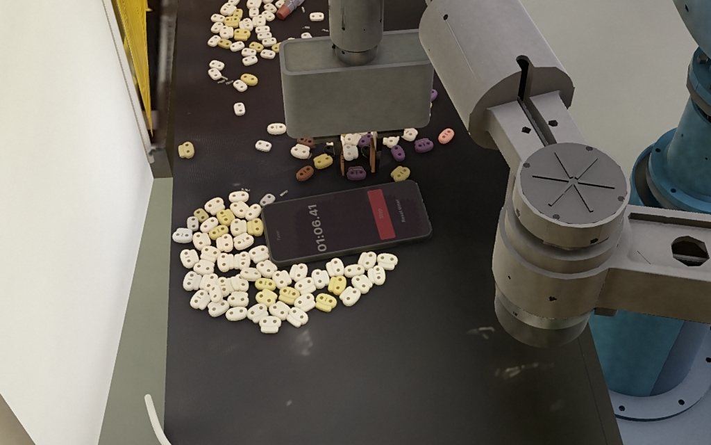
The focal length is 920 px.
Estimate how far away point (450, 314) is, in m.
0.86
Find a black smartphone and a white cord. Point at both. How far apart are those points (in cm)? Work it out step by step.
Black smartphone: pixel (335, 217), depth ≈ 91.7 cm
White cord: pixel (148, 399), depth ≈ 83.4 cm
Difference in the image plane ≈ 23.6 cm
Depth difference = 91.7 - 83.4 = 8.3 cm
Total distance = sqrt(difference in the image plane^2 + depth difference^2) = sqrt(23.6^2 + 8.3^2) = 25.0 cm
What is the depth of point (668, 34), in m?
2.19
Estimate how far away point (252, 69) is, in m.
1.06
